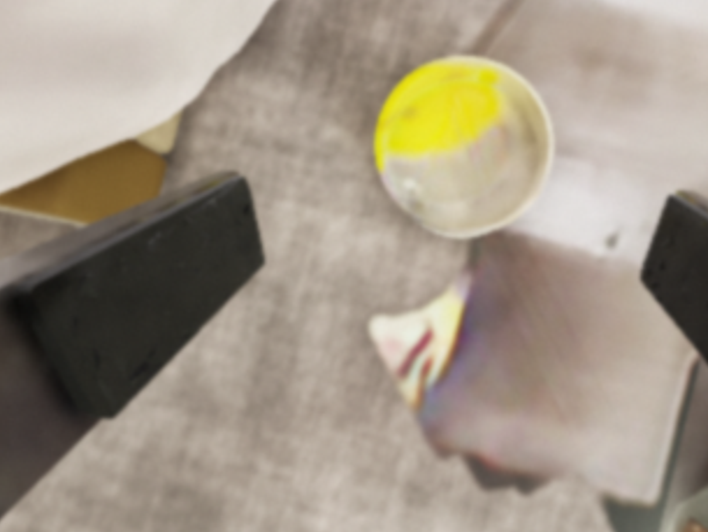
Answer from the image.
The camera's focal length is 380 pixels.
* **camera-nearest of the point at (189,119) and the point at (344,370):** the point at (344,370)
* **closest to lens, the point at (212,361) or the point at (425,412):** the point at (425,412)
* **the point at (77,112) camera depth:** 14.4 cm
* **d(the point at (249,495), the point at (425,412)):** 9.2 cm
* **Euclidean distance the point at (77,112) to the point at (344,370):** 12.9 cm
